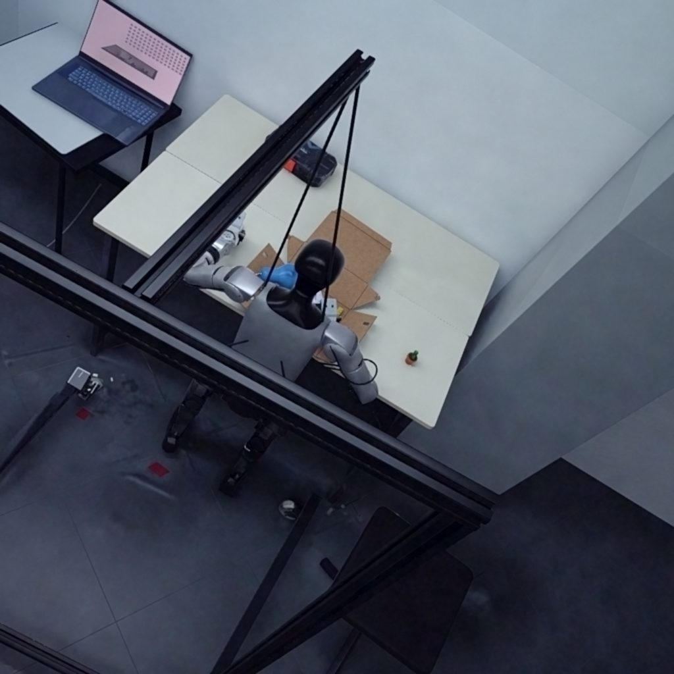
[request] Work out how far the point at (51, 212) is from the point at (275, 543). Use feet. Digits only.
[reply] 6
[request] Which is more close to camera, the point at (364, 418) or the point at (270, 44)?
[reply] point at (270, 44)
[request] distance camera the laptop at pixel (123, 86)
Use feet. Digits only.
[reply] 9
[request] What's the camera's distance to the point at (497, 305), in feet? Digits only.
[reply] 9
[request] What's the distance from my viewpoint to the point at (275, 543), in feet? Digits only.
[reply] 9
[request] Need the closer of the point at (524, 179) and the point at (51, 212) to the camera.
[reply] point at (524, 179)
